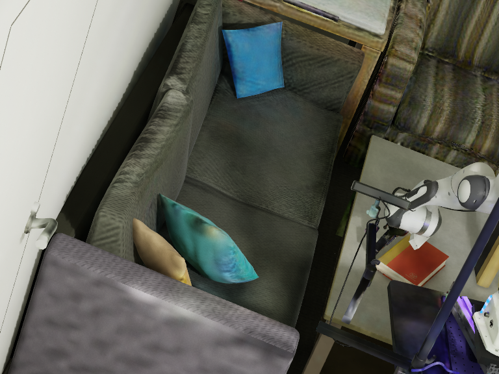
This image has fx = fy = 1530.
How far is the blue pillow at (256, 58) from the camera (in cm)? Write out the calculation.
Real span ≈ 25.1 cm
Edge pixels: (252, 28), (261, 93)
Span in pixels = √((261 − 252)² + (93 − 28)²) = 66 px
Depth = focal length × real span / span in pixels = 1530 × 25.1 / 66 = 581.9 cm
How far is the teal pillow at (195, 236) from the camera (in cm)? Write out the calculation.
Real span ≈ 35.1 cm
Edge pixels: (161, 204), (244, 282)
Span in pixels = √((244 − 161)² + (282 − 204)²) = 114 px
Depth = focal length × real span / span in pixels = 1530 × 35.1 / 114 = 471.1 cm
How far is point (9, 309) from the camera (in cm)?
423.9
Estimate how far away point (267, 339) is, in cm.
437.1
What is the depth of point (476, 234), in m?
5.437
